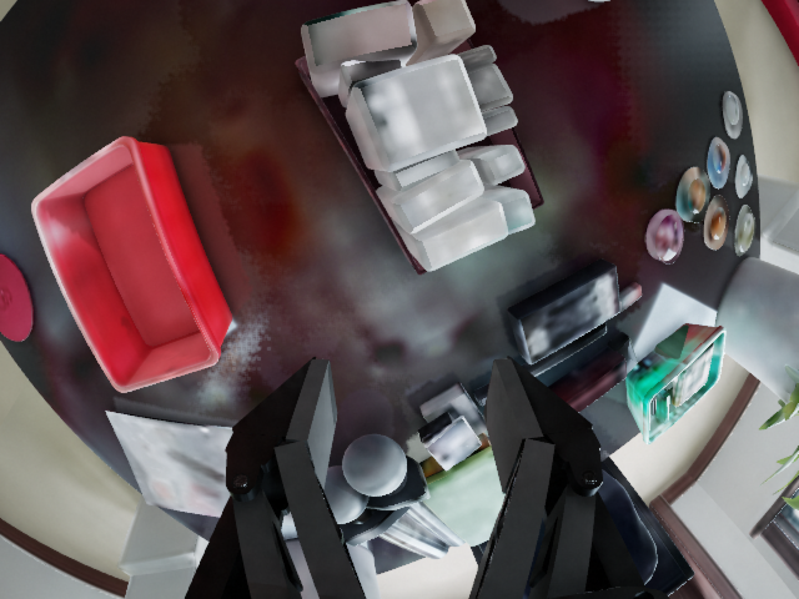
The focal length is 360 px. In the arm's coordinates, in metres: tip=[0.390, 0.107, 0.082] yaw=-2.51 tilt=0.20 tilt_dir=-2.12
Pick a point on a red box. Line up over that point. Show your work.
Red box: at (129, 271)
Going straight down, the gripper lands at: (370, 271)
Gap right in the picture ≈ -0.183 m
Gap up in the picture ≈ 0.017 m
Picture right, in the arm's axes = (cos(yaw), sin(yaw)) = (cos(-2.51), sin(-2.51)) = (-0.807, -0.590)
Picture up, in the arm's axes = (-sin(yaw), cos(yaw)) = (0.590, -0.807)
Move = gap right · picture right + gap up · picture up = -0.183 · (-0.807, -0.590) + 0.017 · (0.590, -0.807) = (0.158, 0.094) m
New position = tip + move = (0.390, 0.107) + (0.158, 0.094) = (0.548, 0.201) m
Length of the move = √(0.158² + 0.094²) = 0.184 m
Lined up before the move (within 0.02 m)? 0.184 ≥ 0.02, so no
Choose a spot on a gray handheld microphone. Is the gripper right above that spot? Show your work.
Gray handheld microphone: at (388, 469)
Going straight down, the gripper lands at: (370, 271)
Gap right in the picture ≈ 0.002 m
Gap up in the picture ≈ -0.143 m
Picture right, in the arm's axes = (cos(yaw), sin(yaw)) = (cos(-2.51), sin(-2.51)) = (-0.807, -0.590)
Picture up, in the arm's axes = (-sin(yaw), cos(yaw)) = (0.590, -0.807)
Move = gap right · picture right + gap up · picture up = 0.002 · (-0.807, -0.590) + (-0.143) · (0.590, -0.807) = (-0.086, 0.114) m
New position = tip + move = (0.390, 0.107) + (-0.086, 0.114) = (0.304, 0.221) m
Length of the move = √((-0.086)² + 0.114²) = 0.143 m
Lined up (within 0.02 m)? 0.143 ≥ 0.02, so no
